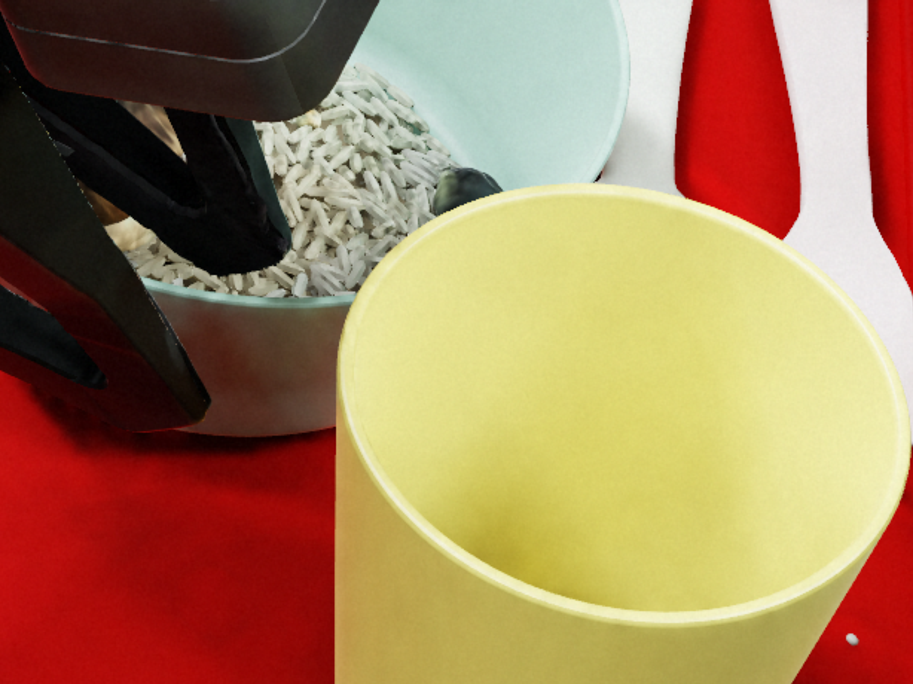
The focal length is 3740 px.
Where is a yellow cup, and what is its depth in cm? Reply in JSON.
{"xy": [681, 384], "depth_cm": 53.5}
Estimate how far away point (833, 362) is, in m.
0.51
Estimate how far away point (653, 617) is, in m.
0.47
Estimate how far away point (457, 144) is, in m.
0.63
